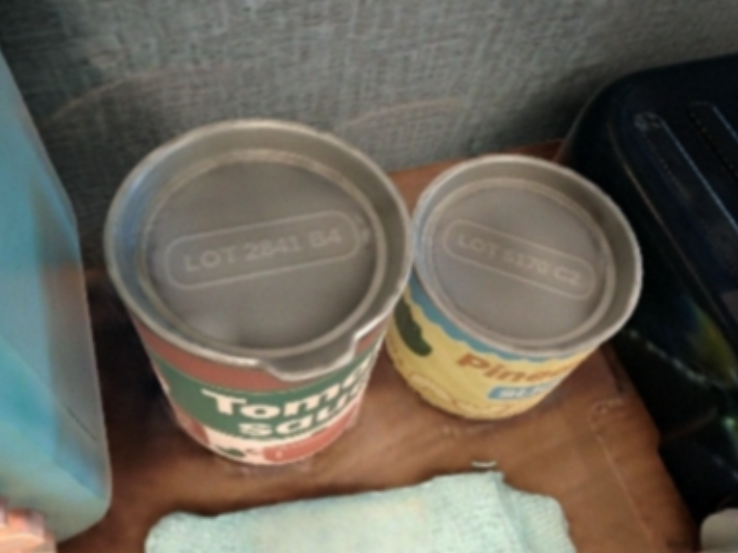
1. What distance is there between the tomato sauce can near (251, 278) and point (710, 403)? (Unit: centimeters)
~14.2 cm
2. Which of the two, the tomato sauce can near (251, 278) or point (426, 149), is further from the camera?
Point (426, 149) is deeper.
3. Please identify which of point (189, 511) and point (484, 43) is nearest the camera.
The closer one is point (189, 511).
